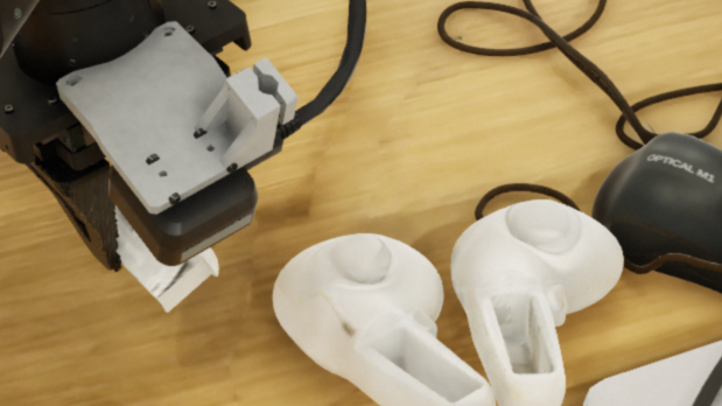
Quick one: depth of the black laptop power cord at pixel (706, 396)? No need to be exact.
=> 0.95 m
What's the distance to the black mouse cord at pixel (532, 16) from the camera position? No need to be exact.
=> 1.11 m
Camera distance of the surface at (226, 123)? No need to be exact.
=> 0.86 m
Using depth, how far is the black mouse cord at pixel (532, 16) from the black laptop power cord at pixel (706, 396)? No need to be exact.
=> 0.23 m
Tell me the distance from the viewpoint to the surface at (616, 203). No need to be exact.
=> 1.02 m
how far away is the surface at (519, 242) from the surface at (168, 158)
No need to be exact.
=> 0.18 m
Estimate the camera's range to the surface at (539, 230). No need to be exact.
=> 0.97 m
What is the depth value of the surface at (168, 158)? No need to be exact.
=> 0.85 m
